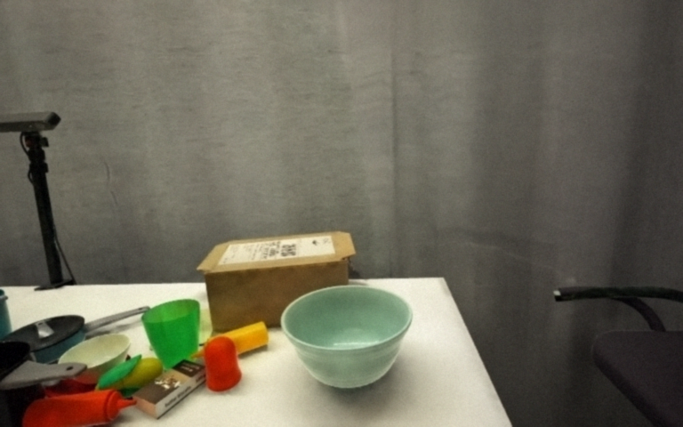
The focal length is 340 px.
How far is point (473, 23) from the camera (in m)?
0.89
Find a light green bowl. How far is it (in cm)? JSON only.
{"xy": [362, 332], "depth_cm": 50.8}
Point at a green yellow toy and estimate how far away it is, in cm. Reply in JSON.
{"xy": [138, 366], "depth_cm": 43.8}
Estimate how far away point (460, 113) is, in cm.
93.4
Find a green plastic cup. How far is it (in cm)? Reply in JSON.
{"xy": [169, 326], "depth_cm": 46.3}
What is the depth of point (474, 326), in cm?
105.9
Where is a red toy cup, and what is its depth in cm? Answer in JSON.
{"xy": [225, 371], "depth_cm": 43.8}
